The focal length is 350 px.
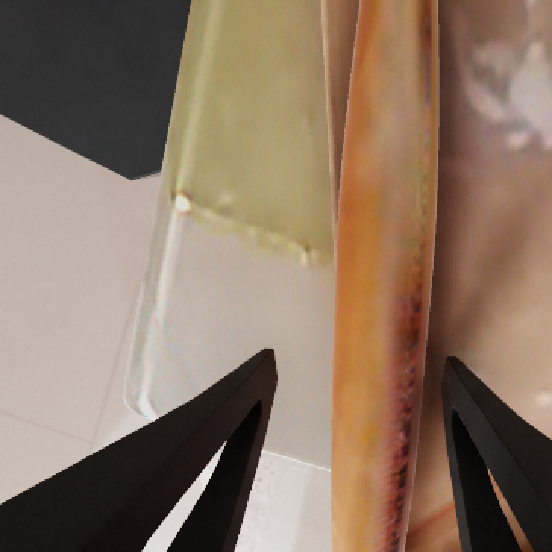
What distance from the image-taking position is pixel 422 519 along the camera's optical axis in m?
0.131

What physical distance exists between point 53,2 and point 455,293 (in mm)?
436

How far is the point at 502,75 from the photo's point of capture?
7.1 cm

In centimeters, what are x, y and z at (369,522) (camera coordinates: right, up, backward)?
(3.1, -7.1, -10.0)

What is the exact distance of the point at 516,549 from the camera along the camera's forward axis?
0.067m

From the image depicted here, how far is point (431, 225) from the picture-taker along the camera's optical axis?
72 millimetres

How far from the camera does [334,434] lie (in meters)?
0.101

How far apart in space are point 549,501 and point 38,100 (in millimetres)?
484

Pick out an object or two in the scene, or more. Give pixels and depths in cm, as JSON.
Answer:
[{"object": "wooden rolling pin", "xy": [361, 525], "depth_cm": 10.2}]

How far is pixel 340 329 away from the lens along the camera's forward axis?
3.43 inches

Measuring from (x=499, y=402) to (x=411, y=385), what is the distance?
0.074ft

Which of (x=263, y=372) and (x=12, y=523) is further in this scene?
(x=263, y=372)

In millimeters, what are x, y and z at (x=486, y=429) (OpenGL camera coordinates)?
(44, -31, -62)

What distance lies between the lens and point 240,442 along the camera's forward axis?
9.9 cm

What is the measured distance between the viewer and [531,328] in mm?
91

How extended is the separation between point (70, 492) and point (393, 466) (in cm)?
7.2
